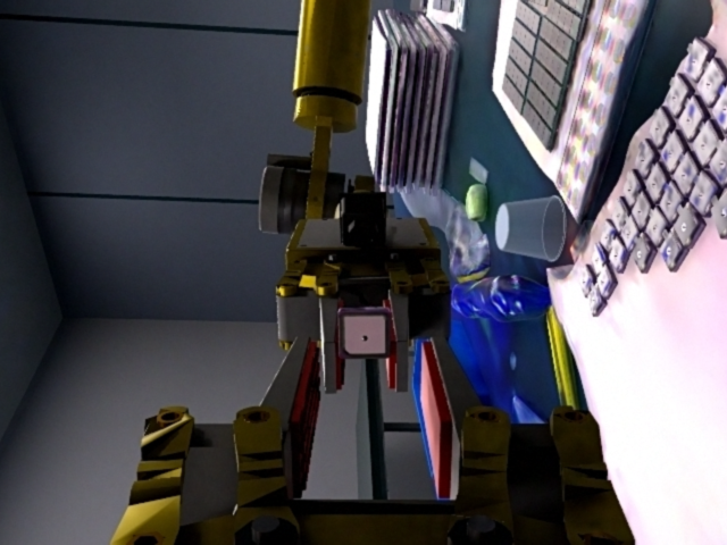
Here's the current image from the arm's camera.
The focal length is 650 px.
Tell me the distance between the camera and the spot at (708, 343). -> Somewhere near 37.5 cm.
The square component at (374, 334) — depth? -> About 26.2 cm from the camera.
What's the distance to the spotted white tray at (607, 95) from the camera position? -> About 58.4 cm from the camera.
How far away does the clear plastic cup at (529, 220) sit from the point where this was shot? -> 69.3 cm, roughly.
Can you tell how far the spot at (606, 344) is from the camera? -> Roughly 50.8 cm.
